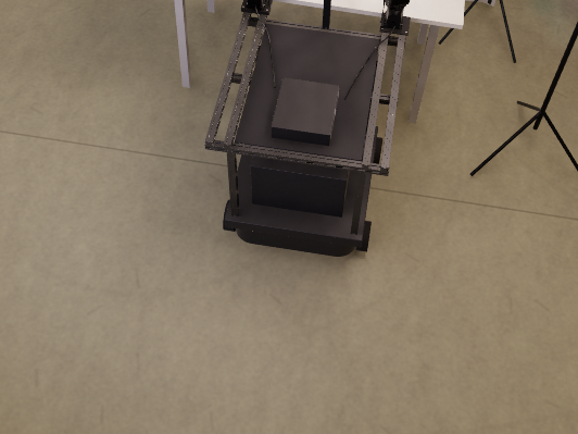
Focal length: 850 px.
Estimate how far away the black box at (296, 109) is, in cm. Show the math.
Physical size: about 23.2 cm
Edge pixels: (276, 107), (334, 115)
Size in pixels = sqrt((334 - 276)^2 + (115 - 107)^2) = 59 px
Distance from the camera = focal length * physical size / size in pixels = 850 * 23.2 / 59 = 334.2 cm
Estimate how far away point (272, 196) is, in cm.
361.9
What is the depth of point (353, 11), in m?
3.736
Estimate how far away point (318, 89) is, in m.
3.367
